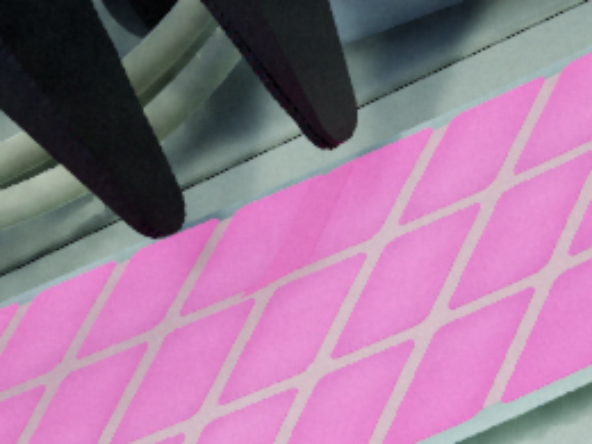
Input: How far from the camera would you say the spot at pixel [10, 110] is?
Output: 475mm
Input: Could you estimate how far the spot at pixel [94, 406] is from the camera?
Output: 474mm
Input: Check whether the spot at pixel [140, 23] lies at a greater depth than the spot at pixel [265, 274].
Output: yes
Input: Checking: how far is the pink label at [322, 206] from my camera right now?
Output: 476mm
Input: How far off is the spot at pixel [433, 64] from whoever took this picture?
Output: 501mm
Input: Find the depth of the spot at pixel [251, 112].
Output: 530mm
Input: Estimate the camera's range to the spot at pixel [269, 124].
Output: 523mm
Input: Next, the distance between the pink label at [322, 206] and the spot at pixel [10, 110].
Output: 34mm
